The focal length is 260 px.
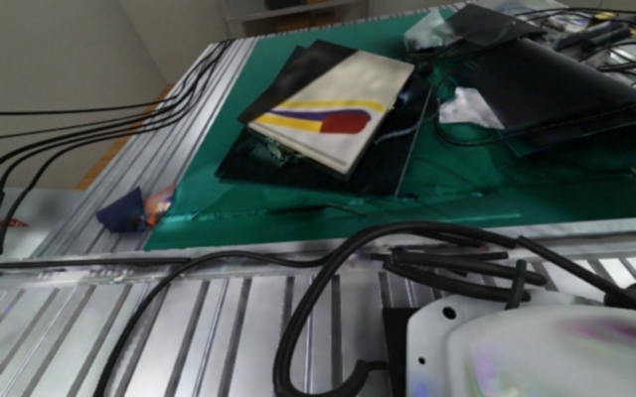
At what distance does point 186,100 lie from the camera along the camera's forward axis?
67.1 cm

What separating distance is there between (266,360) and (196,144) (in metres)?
0.464

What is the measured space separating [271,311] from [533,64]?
525 millimetres

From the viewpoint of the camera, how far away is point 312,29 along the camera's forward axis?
2.987 ft

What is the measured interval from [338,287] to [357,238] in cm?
5.4

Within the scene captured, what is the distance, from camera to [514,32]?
516 millimetres

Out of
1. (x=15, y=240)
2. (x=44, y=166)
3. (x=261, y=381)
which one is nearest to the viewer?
(x=261, y=381)

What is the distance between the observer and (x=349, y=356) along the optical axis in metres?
0.184

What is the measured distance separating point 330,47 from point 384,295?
455 mm

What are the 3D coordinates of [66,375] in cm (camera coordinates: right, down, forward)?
(-19.8, 13.9, 20.4)

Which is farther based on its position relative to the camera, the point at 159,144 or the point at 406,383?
the point at 159,144

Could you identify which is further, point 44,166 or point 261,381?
point 44,166

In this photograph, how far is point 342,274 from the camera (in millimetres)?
226

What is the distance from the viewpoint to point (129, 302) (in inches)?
9.40

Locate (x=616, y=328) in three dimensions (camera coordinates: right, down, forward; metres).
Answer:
(0.118, 0.051, 0.103)

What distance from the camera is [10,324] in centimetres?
24.2

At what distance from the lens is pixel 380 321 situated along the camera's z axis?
0.644 feet

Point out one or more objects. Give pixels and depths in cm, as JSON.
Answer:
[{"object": "book", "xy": [361, 83], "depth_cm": 36.6}, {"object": "dark cylinder", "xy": [609, 36], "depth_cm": 50.7}, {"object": "paper scrap", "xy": [470, 101], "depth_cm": 45.3}]
